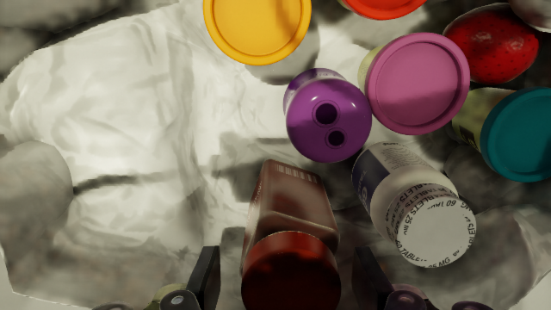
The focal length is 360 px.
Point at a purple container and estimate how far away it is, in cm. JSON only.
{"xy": [321, 120], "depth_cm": 17.9}
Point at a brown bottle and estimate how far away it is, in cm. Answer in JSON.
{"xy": [276, 205], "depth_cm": 18.2}
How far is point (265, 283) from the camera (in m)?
0.154
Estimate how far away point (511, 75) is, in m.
0.195
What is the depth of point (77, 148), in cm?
19.0
